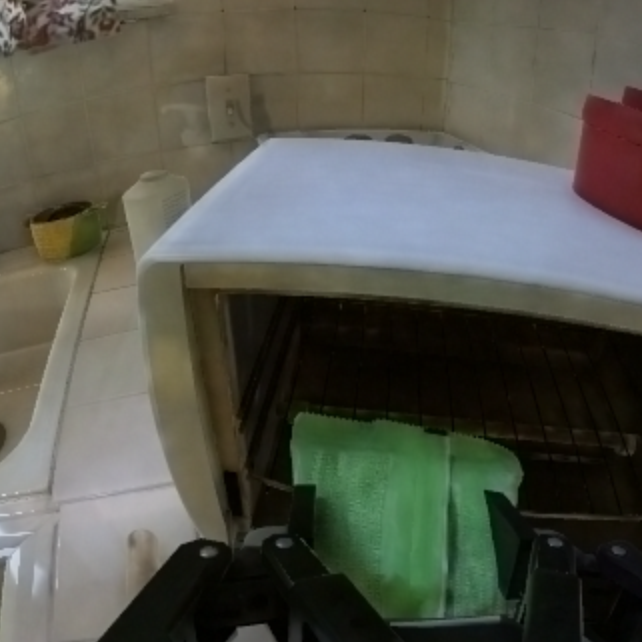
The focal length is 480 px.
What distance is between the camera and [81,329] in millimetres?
502

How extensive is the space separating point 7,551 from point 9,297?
519 millimetres

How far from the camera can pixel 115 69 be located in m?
0.640

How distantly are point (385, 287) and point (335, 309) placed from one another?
23.7cm

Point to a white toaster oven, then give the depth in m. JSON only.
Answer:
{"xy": [259, 245], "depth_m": 0.165}

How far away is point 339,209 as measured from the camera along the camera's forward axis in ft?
0.646

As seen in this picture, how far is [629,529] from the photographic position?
0.253 m

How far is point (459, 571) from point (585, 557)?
0.135 ft

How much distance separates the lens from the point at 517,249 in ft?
0.556

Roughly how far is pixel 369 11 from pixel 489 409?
0.677 m

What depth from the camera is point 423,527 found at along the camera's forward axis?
0.141 m

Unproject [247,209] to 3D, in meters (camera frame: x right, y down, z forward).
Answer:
(-0.030, -0.048, 0.199)

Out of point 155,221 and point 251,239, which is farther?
point 155,221

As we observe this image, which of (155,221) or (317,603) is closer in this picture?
(317,603)

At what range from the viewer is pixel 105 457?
13.43 inches

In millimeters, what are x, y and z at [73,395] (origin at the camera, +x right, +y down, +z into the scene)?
(-230, 61, 405)

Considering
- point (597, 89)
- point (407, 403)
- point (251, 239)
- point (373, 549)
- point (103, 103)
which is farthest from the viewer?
point (103, 103)

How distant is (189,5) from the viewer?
2.037ft
